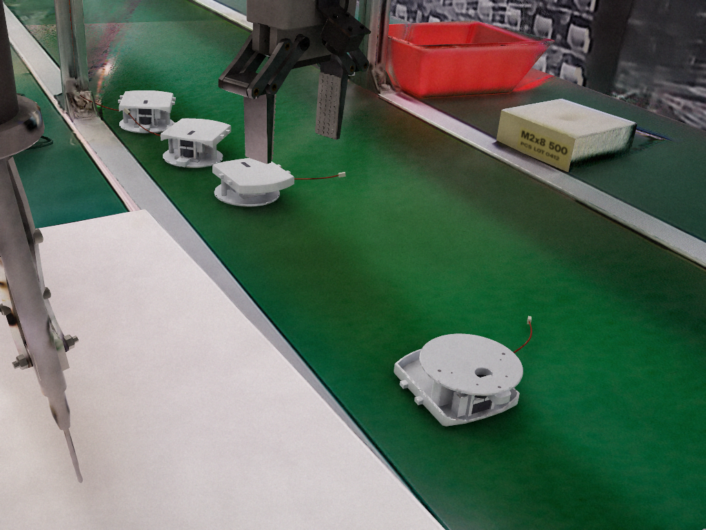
How far is point <482, 428> from where the picture was taken?

48.3 centimetres

The cream rectangular block at <545, 134> and the white plastic housing at <249, 173>: which is further from the camera?

The cream rectangular block

Given 200 centimetres, is the red plastic bin at <473, 50> nearer the camera than that? Write 1 for yes and 0 for no.

1

